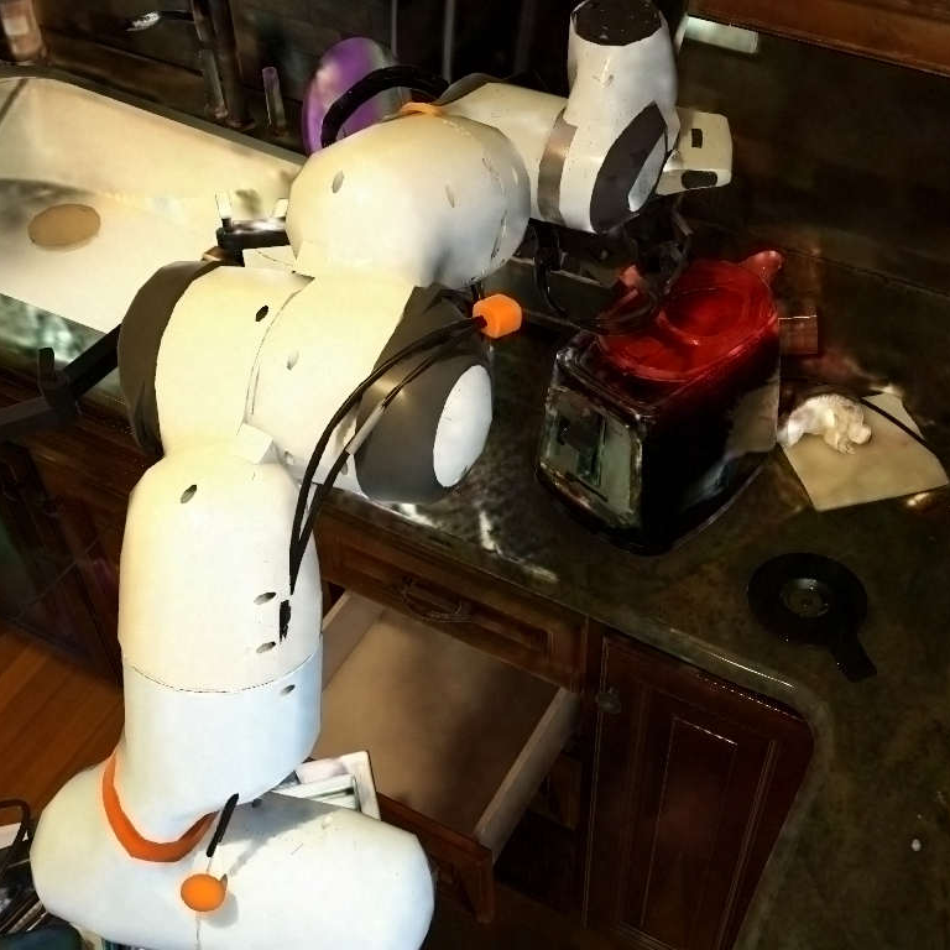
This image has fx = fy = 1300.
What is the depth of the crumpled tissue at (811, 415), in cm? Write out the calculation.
True size: about 8.7 cm
Edge pixels: (783, 413), (863, 421)
Size in pixels = sqrt((863 - 783)^2 + (421 - 413)^2) = 80 px
Depth = focal length * true size / size in pixels = 1300 * 8.7 / 80 = 141.4 cm
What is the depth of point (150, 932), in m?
0.783
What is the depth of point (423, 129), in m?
0.755
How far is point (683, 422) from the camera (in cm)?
124.0
